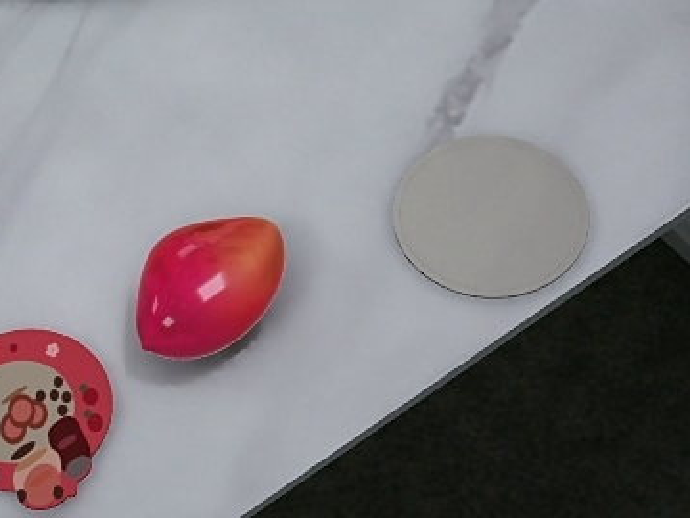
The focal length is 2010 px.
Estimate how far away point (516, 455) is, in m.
1.960
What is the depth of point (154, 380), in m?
1.235
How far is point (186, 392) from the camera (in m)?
1.228
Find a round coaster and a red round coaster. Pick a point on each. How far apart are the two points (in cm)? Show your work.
Round coaster: pixel (514, 219), depth: about 127.2 cm
Red round coaster: pixel (6, 438), depth: about 121.9 cm
Offset across the image: about 34.4 cm
Depth offset = 127.2 - 121.9 = 5.3 cm
Distance = sqrt(offset across the image^2 + depth offset^2) = sqrt(34.4^2 + 5.3^2) = 34.8 cm
